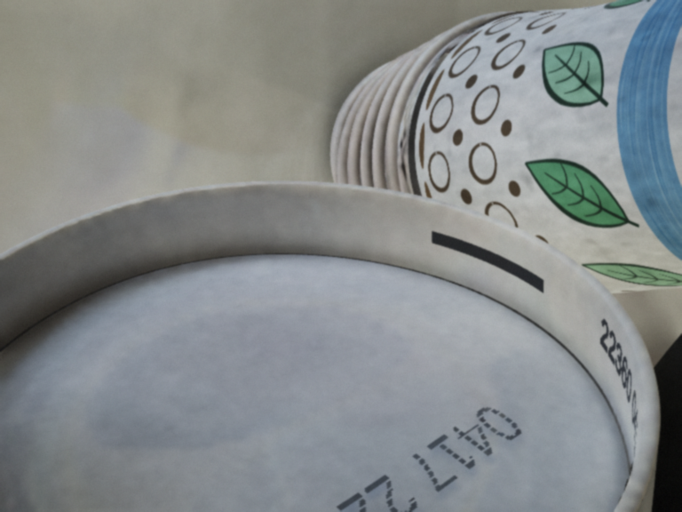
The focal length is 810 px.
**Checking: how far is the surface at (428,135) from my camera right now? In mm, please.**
About 209 millimetres from the camera.

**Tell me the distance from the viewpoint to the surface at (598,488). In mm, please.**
About 60 millimetres from the camera.

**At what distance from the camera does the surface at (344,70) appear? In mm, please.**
Close to 275 millimetres.

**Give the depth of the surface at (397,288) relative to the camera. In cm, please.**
That's 8.4 centimetres.

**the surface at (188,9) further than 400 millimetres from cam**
No.

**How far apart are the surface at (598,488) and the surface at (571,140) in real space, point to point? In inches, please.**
It comes to 4.6 inches.

